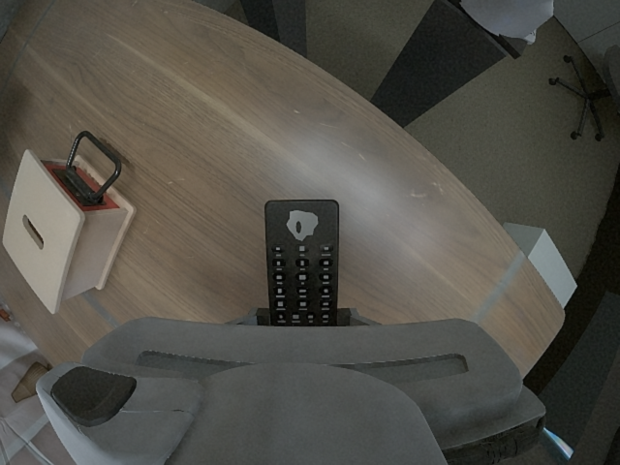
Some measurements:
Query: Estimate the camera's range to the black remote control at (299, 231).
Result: 0.167 metres.
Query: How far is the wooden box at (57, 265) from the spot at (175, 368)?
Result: 0.252 metres.
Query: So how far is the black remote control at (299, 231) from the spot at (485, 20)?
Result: 0.411 metres.
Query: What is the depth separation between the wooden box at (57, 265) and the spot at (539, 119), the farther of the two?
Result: 0.893 metres.
